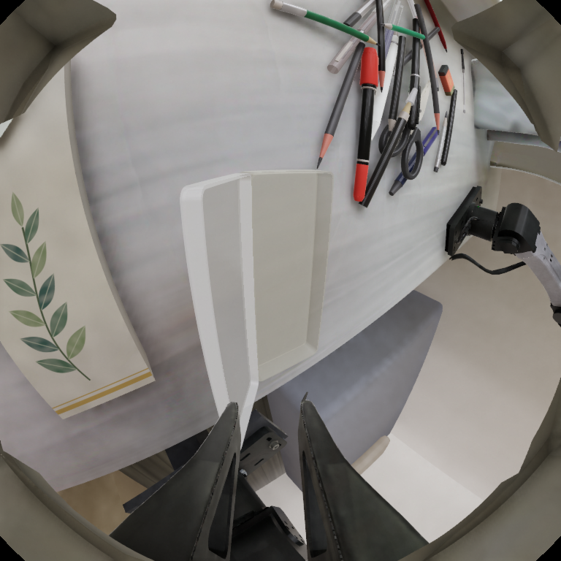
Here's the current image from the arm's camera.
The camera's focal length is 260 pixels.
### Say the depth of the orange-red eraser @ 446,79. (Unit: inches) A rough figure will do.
9

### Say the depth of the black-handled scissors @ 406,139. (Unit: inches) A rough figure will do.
8

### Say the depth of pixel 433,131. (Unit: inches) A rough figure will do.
10

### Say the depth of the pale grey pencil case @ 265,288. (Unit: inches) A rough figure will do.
8

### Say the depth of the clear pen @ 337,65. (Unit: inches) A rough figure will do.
6

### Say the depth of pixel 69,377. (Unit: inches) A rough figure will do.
4

